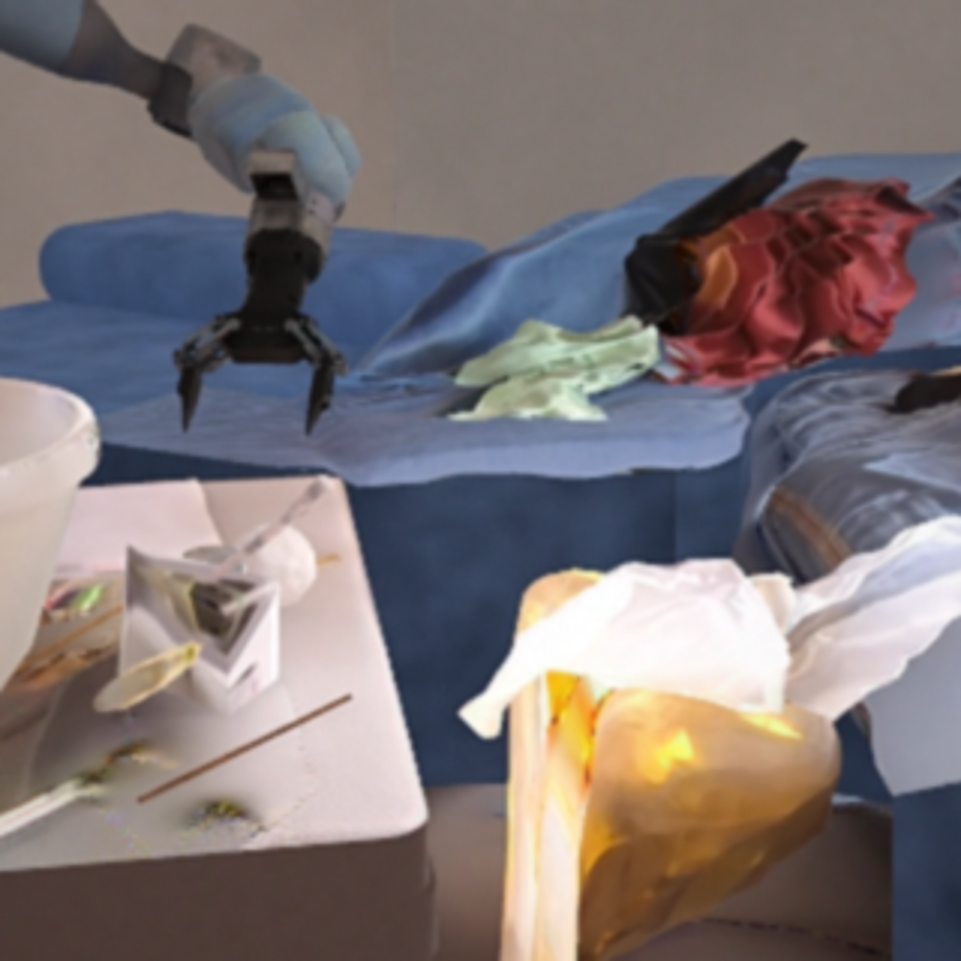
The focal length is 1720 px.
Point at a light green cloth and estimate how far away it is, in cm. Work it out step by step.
Location: (569, 367)
Opposite edges: (462, 367), (647, 367)
Apparent size = 647 - 462 = 185 px
True size ≈ 25.9 cm
Depth = focal length × true size / apparent size = 1720 × 25.9 / 185 = 240.8 cm
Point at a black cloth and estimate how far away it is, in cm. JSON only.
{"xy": [647, 274], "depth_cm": 244.7}
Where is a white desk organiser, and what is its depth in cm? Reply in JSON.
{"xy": [229, 656], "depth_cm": 115.7}
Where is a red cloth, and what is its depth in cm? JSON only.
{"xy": [791, 307], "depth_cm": 233.6}
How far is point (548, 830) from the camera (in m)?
1.30
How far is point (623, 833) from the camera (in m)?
1.60
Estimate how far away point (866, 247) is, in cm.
235.7
